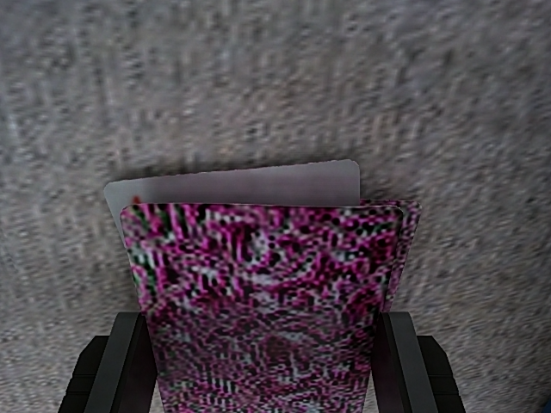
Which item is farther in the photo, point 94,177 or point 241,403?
point 241,403

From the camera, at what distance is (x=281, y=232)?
100 millimetres

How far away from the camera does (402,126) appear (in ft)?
0.34

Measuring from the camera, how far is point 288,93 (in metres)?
0.10

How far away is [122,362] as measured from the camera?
4.07 inches

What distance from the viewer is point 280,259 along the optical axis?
0.343 feet

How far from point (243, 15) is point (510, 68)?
0.05 m

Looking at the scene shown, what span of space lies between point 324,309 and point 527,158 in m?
0.06

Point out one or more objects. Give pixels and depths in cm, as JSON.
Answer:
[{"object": "pink card", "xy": [303, 321], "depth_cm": 11.7}]

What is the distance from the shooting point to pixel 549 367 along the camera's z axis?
0.518ft

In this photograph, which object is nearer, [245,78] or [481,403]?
[245,78]

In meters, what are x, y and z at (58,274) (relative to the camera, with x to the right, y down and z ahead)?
(-0.059, 0.018, 0.132)

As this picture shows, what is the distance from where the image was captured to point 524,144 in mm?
107

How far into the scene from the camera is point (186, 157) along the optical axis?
0.11 meters

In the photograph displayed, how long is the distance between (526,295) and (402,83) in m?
0.08

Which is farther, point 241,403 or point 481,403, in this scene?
point 481,403

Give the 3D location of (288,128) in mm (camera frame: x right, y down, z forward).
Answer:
(3, -17, 105)

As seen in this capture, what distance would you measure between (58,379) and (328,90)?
133mm
